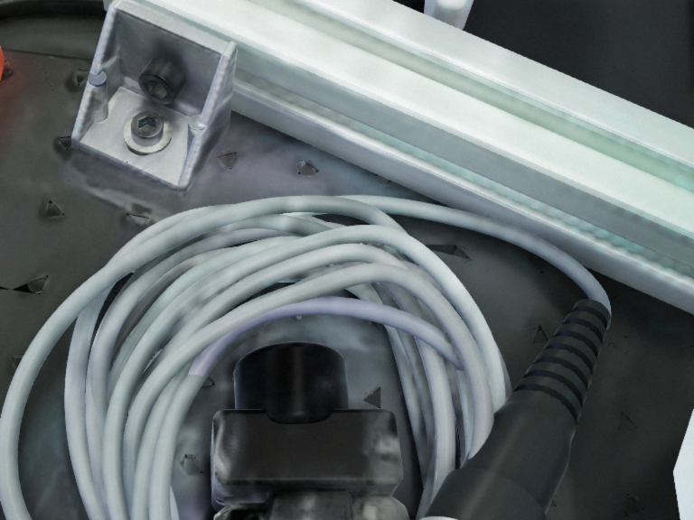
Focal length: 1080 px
Can you see whether point [97, 221] or the black handheld cylinder @ [477, 488] is farther from the camera?
Answer: point [97, 221]
Can you see whether point [175, 207] or point [83, 305] is farther from the camera?
Answer: point [175, 207]
Can you see whether point [576, 21] or point [595, 398] is farther from the camera?
Answer: point [576, 21]
Can you see whether point [227, 143] or the gray coiled cable @ [438, 366] is farther from the camera?
Answer: point [227, 143]
What distance separates point [384, 241] from the camera? A rough figure will do.
Answer: 12 inches
What's the straight distance from the black handheld cylinder @ [477, 488] over to point [175, 207]? A rough figure will do.
Answer: 5 inches
